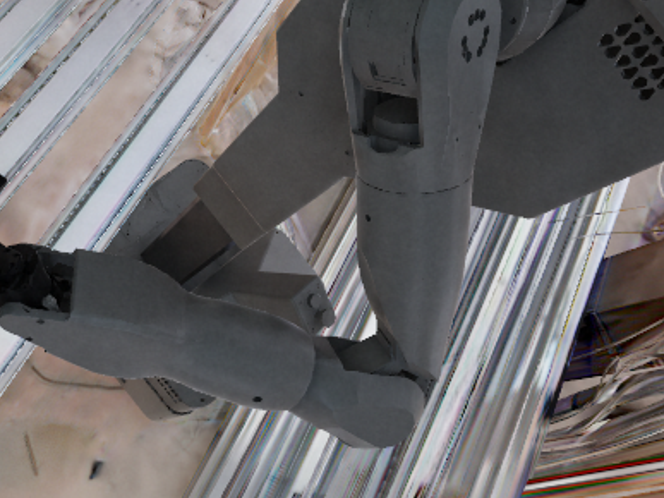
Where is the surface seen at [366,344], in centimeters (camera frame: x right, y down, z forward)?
(3.8, 11.1, 88.9)

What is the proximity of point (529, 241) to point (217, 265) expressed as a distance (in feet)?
3.23

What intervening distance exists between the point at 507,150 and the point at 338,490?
1.21 meters

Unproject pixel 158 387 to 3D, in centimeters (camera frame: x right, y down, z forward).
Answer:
(-39.8, 31.9, 168.1)

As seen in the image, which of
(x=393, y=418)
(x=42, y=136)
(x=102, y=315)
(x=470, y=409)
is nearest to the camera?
(x=102, y=315)

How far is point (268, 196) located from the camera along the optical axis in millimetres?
1236

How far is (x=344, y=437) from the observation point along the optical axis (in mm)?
863

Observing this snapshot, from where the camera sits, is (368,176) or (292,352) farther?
(292,352)

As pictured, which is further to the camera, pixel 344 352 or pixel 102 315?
pixel 344 352

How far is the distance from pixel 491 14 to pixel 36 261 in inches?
18.18

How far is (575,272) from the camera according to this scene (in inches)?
88.57

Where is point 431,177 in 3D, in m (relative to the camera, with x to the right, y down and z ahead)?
(0.090, -0.066, 0.719)

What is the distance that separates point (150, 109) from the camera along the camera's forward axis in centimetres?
117.9

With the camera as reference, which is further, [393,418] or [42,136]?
[42,136]

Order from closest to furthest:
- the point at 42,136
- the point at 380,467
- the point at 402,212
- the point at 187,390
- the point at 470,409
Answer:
the point at 402,212
the point at 42,136
the point at 187,390
the point at 380,467
the point at 470,409

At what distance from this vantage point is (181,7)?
7.666 feet

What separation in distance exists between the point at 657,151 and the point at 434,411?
131.5cm

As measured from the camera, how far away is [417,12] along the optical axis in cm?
64.1

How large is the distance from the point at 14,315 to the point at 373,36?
403mm

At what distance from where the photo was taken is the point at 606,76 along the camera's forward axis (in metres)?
0.77

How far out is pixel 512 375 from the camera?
2.09 meters

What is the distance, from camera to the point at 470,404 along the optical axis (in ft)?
6.82

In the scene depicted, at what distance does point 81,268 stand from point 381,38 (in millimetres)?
347
